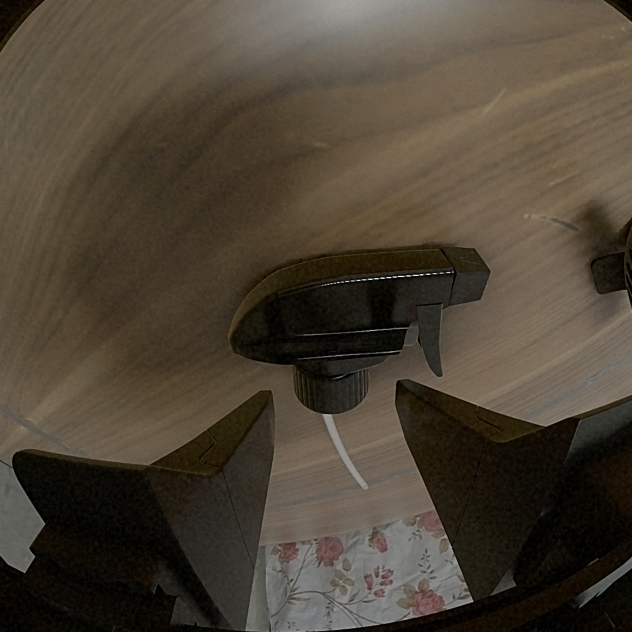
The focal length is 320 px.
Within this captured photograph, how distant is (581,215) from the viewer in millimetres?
106

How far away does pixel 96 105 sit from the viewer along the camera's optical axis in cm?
6.7

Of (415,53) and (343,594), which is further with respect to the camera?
(343,594)

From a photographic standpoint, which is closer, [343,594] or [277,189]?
[277,189]

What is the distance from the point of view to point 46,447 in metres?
0.21

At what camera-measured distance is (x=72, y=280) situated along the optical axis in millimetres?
107

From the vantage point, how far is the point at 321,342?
0.11m

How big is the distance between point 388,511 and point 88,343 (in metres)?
0.43

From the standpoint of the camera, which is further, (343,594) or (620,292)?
(343,594)

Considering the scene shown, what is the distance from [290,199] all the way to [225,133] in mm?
29

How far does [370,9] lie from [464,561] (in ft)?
0.48

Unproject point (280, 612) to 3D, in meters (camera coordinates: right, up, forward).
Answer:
(-0.067, -0.575, 0.436)

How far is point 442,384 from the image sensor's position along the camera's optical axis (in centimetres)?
17.7

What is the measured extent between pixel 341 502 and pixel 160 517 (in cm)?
35.5

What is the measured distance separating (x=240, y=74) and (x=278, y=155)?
28 millimetres

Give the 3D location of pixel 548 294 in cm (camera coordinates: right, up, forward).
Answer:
(12.0, 1.1, 13.7)

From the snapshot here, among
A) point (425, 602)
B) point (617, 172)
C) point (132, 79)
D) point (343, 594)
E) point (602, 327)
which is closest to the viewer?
point (132, 79)

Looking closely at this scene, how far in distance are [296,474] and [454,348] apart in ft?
0.58

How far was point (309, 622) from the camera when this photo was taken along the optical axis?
0.40 metres

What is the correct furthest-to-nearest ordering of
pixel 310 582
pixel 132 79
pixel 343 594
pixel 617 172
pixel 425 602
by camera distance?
pixel 310 582 → pixel 343 594 → pixel 425 602 → pixel 617 172 → pixel 132 79

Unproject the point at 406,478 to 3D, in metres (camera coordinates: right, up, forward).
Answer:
(0.093, -0.165, 0.292)

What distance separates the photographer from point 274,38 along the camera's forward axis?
0.210ft

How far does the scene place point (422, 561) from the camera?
40.7 centimetres
